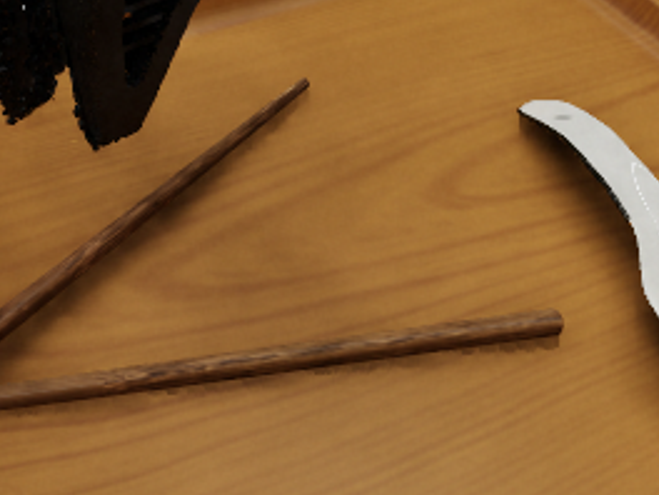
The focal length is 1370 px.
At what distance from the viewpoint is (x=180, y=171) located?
1.273 ft

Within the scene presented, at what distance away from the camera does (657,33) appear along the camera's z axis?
45.8 centimetres

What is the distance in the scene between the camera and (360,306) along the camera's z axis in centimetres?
35.9

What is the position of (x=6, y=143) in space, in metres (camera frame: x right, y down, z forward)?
(-0.097, -0.031, 0.407)

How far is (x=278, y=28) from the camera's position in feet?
1.511

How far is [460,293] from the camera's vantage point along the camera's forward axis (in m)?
0.364

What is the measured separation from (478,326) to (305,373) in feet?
0.146

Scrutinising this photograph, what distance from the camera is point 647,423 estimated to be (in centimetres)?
33.1

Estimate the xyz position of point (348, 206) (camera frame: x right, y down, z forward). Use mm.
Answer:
(5, -12, 390)

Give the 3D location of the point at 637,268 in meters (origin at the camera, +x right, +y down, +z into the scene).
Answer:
(0.082, 0.006, 0.374)

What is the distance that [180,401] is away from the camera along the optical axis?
1.085 feet

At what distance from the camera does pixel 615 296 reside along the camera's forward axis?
365mm

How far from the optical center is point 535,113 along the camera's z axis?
414mm
